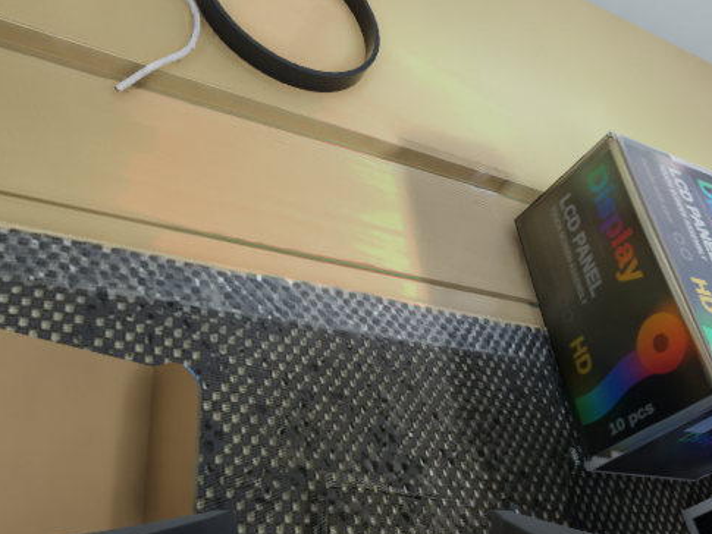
Along the viewing direction, how far away is the white cable at column 160, row 63?
Answer: ~43.8 cm.
Along the viewing direction, how far away is point column 612, row 187?
Answer: ~44.4 cm.
Along the viewing direction, how far away is point column 332, row 154?
Answer: ~49.0 cm.
